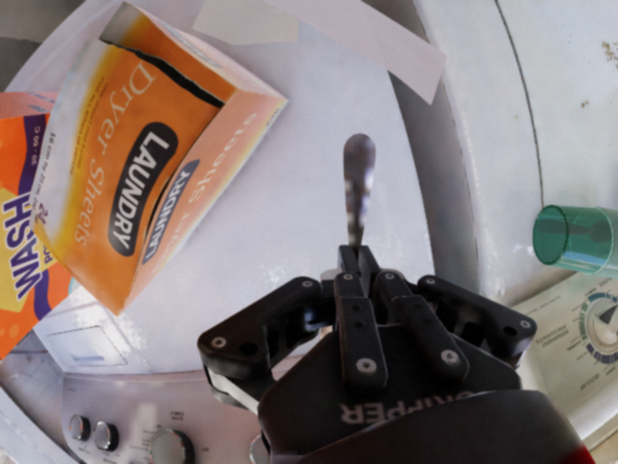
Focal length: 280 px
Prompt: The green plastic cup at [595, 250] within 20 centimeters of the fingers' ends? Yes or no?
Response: No

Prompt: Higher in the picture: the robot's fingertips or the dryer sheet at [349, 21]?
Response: The dryer sheet at [349, 21]

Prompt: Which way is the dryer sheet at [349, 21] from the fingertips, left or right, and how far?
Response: Right 0.6 centimeters

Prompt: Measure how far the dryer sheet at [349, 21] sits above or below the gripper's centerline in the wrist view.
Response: Up 16.5 centimeters

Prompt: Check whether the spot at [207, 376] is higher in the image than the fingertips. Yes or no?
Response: No

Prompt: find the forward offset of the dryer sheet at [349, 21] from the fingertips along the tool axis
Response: 6.7 centimeters

